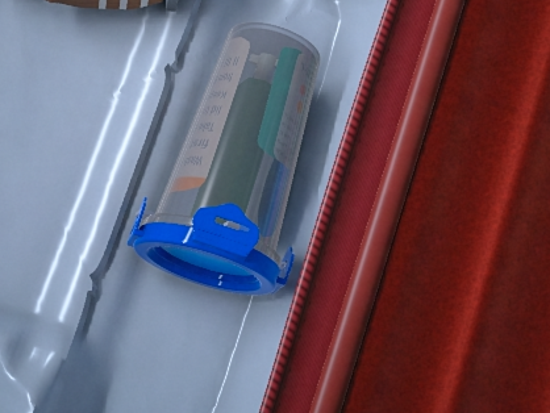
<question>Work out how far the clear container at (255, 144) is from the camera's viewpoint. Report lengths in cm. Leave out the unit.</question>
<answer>73.4</answer>
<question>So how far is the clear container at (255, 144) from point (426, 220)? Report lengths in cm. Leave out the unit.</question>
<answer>43.4</answer>
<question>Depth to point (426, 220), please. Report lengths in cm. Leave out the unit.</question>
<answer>30.4</answer>
